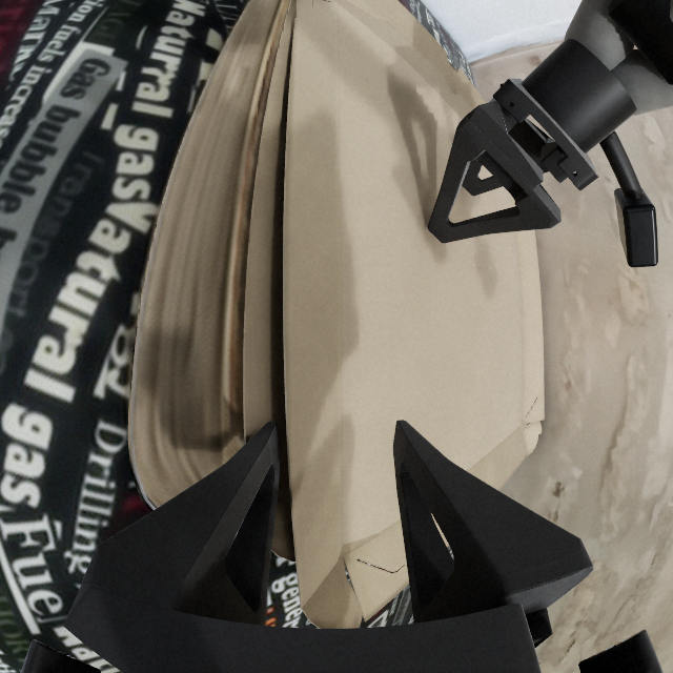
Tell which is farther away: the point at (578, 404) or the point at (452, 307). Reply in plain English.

Of the point at (578, 404) and the point at (452, 307), the one with the larger depth is the point at (578, 404).

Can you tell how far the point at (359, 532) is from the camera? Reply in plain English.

The point at (359, 532) appears at a camera distance of 14.4 cm.

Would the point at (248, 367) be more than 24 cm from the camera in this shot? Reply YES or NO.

NO

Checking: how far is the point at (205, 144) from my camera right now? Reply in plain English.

The point at (205, 144) lies at roughly 12.3 cm from the camera.

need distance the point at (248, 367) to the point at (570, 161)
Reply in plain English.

The direct distance between the point at (248, 367) and the point at (570, 161) works out to 16.8 cm.

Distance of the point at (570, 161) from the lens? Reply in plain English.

The camera sees the point at (570, 161) at a depth of 11.8 cm.

